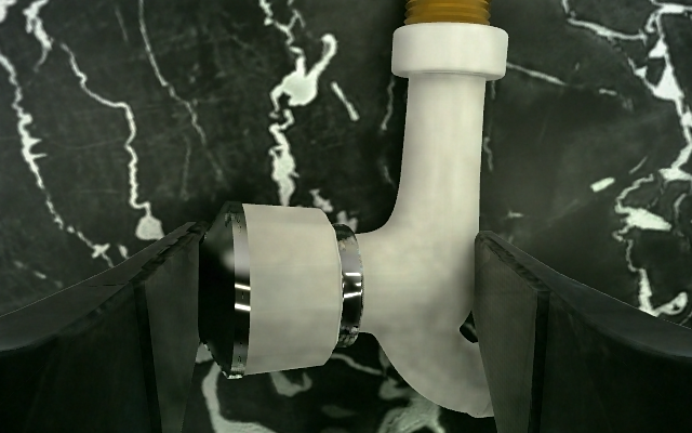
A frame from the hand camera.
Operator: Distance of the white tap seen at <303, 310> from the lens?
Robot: ~12.2cm.
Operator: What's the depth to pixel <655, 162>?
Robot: ~16.1cm.
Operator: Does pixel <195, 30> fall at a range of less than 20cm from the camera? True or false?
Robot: True.
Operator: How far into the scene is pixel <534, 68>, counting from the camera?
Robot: ~15.6cm.
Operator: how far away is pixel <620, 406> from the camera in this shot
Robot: ~8.0cm.
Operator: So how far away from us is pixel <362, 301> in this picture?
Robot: ~13.1cm.
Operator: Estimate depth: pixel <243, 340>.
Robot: ~11.9cm.
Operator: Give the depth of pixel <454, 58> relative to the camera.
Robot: ~13.0cm.
